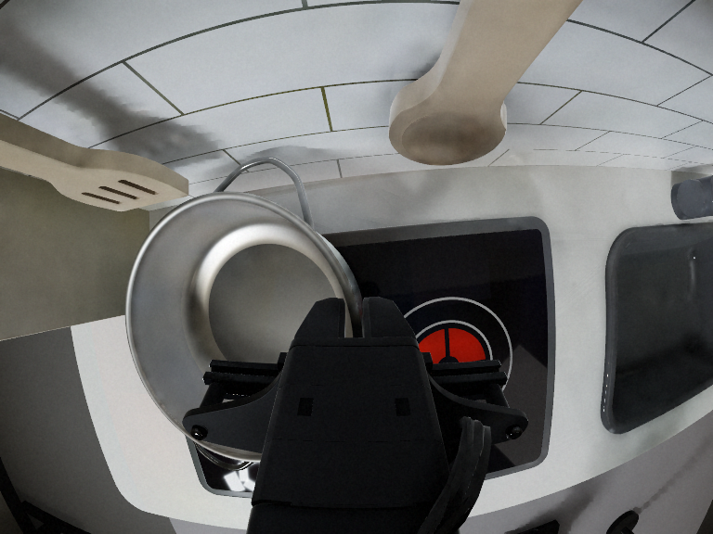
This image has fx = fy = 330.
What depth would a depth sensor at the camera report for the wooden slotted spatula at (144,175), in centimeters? 8.8cm or so.
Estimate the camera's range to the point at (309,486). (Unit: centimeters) The camera is 3.7cm from the point at (309,486).
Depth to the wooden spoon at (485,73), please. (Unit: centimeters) Estimated at 5.5cm.
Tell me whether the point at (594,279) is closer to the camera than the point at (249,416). nope
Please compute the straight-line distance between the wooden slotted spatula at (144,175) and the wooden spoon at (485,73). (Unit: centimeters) 10.0cm or so.
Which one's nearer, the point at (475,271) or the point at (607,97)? Closer: the point at (607,97)
